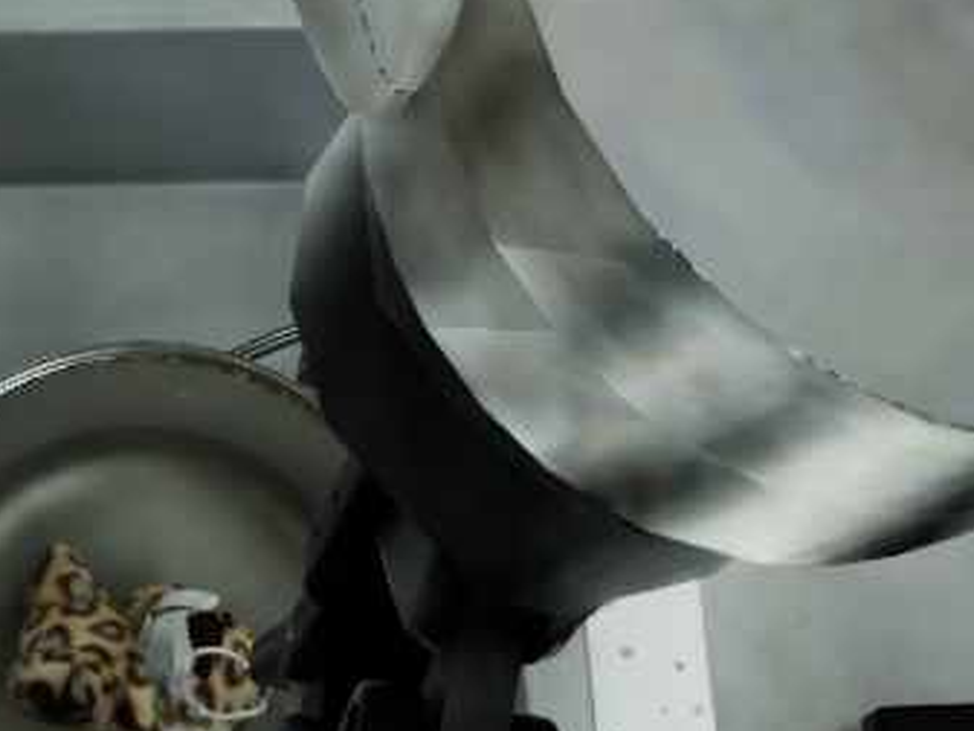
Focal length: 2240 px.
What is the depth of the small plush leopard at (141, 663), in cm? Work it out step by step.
Real size ≈ 6.1 cm
Endpoints: (23, 622), (266, 707)
Size in the image = √((266 − 23)² + (707 − 622)²) = 257 px
Depth = focal length × real size / size in the image = 2240 × 6.1 / 257 = 53.2 cm
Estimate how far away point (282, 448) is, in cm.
53.6
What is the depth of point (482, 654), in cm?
28.3
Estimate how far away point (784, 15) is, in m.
0.15
